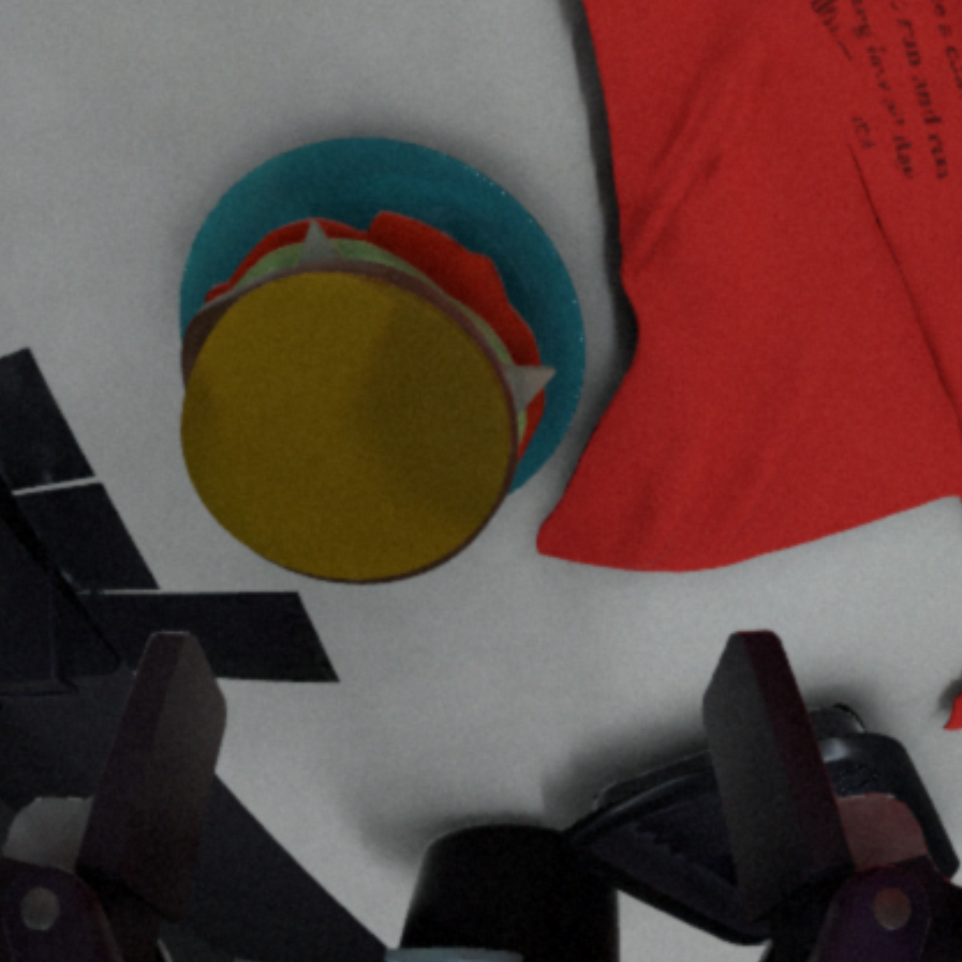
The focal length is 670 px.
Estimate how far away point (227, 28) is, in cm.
12.0
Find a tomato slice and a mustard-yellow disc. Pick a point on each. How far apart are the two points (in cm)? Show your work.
Tomato slice: pixel (419, 241), depth ≈ 12.5 cm
Mustard-yellow disc: pixel (297, 378), depth ≈ 11.2 cm
Difference across the image ≈ 3.5 cm
Depth difference = 12.5 − 11.2 = 1.3 cm
Distance = √(difference across the image² + depth difference²) = √(3.5² + 1.3²) = 3.7 cm
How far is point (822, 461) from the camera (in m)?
0.160
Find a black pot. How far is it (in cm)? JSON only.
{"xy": [491, 903], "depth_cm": 25.9}
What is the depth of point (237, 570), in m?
0.220
